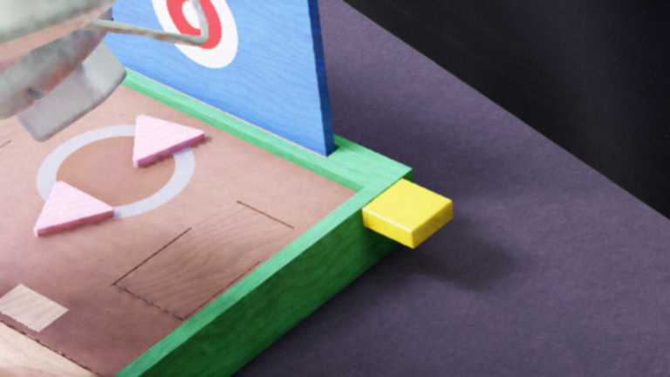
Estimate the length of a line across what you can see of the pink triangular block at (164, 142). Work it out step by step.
True span ≈ 3.0 cm
Opposite edges: (134, 140), (191, 145)
Span in pixels = √((191 − 134)² + (145 − 140)²) = 57 px
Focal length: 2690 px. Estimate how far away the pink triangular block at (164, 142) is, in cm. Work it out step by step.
Distance from the camera = focal length × true span / span in pixels = 2690 × 3.0 / 57 = 141.6 cm
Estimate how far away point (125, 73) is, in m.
1.176
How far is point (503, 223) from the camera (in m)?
1.372
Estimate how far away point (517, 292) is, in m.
1.326
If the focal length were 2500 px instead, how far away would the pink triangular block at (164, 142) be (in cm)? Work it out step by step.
Distance from the camera = focal length × true span / span in pixels = 2500 × 3.0 / 57 = 131.6 cm
